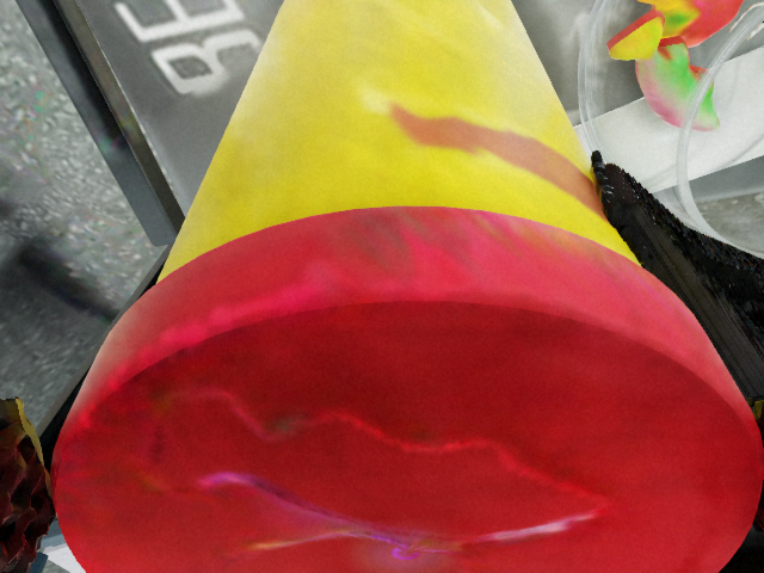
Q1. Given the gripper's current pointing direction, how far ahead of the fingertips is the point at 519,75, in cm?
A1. For the fingertips to be even with the point at 519,75, the arm must advance 4.5 centimetres.

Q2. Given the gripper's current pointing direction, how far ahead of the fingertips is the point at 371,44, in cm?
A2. For the fingertips to be even with the point at 371,44, the arm must advance 4.3 centimetres.

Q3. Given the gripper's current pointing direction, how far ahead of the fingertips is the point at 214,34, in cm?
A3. For the fingertips to be even with the point at 214,34, the arm must advance 13.6 centimetres.

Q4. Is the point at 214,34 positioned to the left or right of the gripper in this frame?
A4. To line up with the point at 214,34, the gripper must shift left.

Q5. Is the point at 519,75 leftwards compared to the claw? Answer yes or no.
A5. No

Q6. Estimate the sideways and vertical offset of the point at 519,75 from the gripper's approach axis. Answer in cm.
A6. The sideways and vertical offset from the gripper's axis to the point at 519,75 is 2.2 centimetres right and 4.9 centimetres up.

